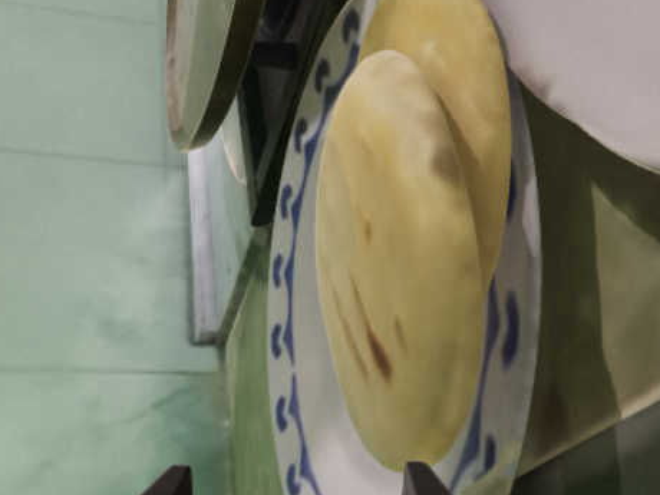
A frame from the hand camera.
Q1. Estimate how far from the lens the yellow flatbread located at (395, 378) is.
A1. 0.156 m

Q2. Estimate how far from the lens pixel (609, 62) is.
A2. 0.135 m

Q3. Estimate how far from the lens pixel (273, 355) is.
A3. 0.344 m

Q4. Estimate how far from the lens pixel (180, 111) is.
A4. 0.473 m

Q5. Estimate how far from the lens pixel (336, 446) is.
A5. 0.283 m

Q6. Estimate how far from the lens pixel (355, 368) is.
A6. 0.187 m

